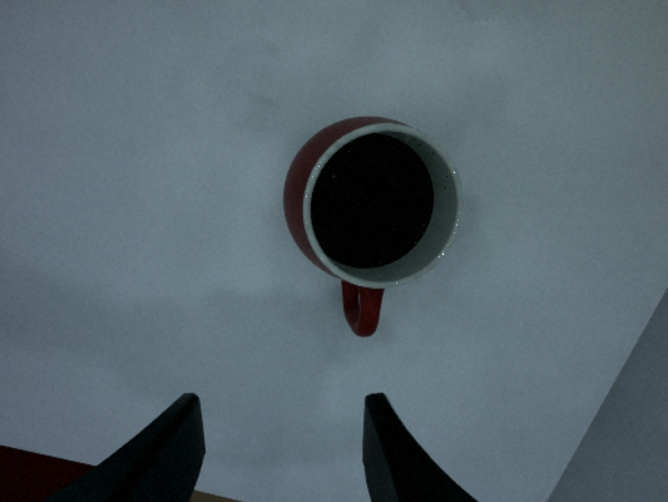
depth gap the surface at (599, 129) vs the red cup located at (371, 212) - 7 cm
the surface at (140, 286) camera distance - 26 cm
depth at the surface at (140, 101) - 24 cm
